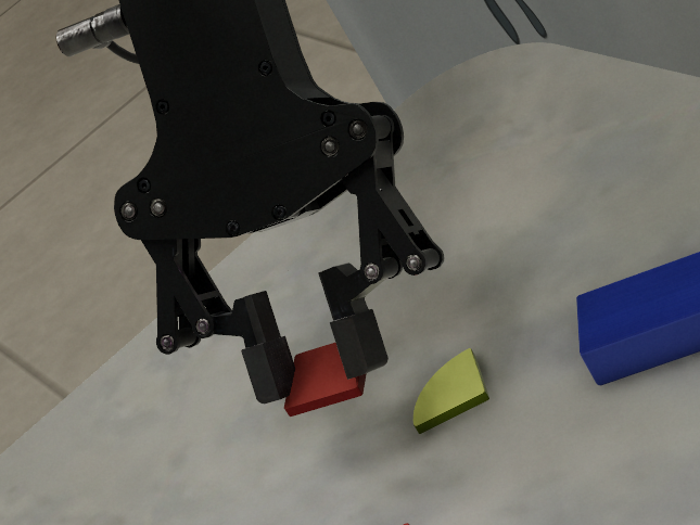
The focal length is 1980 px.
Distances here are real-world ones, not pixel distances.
Distance (the spot at x=71, y=468, the spot at x=414, y=500):
16.2 cm
Distance (the blue rectangular block at x=662, y=322, the spot at x=516, y=254):
10.1 cm
distance from camera to the blue rectangular block at x=662, y=322:
59.6 cm
range to the spot at x=335, y=515:
62.5 cm
the spot at x=165, y=491 z-depth:
67.9 cm
lens-to-spot at x=516, y=254 distance:
68.7 cm
camera range to the spot at x=520, y=370:
63.6 cm
camera range to the spot at x=414, y=500:
61.2 cm
